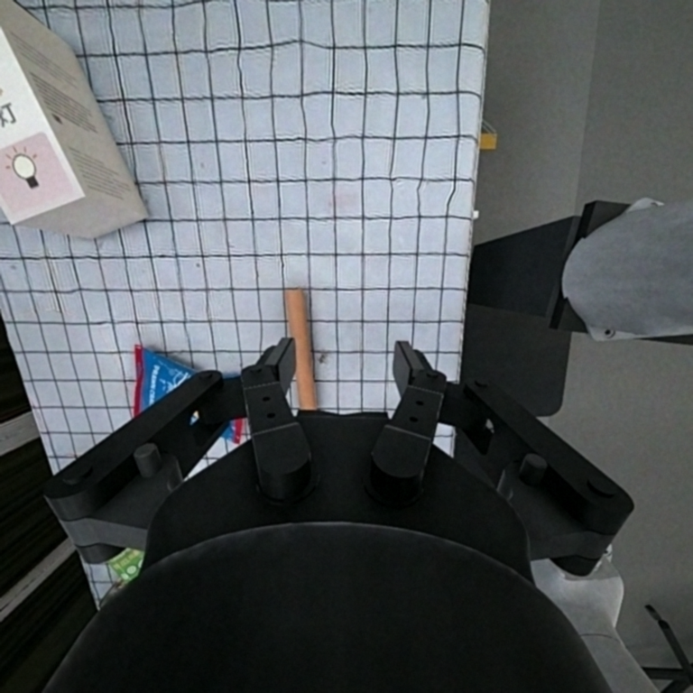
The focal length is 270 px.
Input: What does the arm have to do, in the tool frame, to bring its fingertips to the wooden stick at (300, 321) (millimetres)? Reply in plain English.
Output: The TCP reaches the wooden stick at (300, 321) after a tool-frame translation of 65 millimeters left, 51 millimeters down and 219 millimeters forward.
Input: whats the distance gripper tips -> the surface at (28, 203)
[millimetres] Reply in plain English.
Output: The separation between the fingertips and the surface at (28, 203) measures 394 millimeters.
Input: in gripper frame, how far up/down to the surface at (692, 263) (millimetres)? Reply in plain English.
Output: The up/down move of the end effector in its own frame that lines it up with the surface at (692, 263) is 39 millimeters up.
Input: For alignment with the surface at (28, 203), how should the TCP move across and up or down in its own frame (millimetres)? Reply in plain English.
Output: To line the gripper up with the surface at (28, 203) in its own frame, it should move 339 millimeters left and 93 millimeters up.
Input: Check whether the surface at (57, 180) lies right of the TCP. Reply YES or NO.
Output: NO
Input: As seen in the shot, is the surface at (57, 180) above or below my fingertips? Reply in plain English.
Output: The surface at (57, 180) appears above the fingertips in the shot.
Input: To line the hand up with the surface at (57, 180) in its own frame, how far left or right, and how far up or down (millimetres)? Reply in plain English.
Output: Aligning the claw with the surface at (57, 180) in the gripper's own frame takes 302 millimeters left and 115 millimeters up.
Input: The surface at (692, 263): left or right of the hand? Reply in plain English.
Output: To grasp the surface at (692, 263), the jaws have to slide right.
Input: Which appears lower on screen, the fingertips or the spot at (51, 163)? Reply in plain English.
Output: In the photo, the fingertips appear lower than the spot at (51, 163).
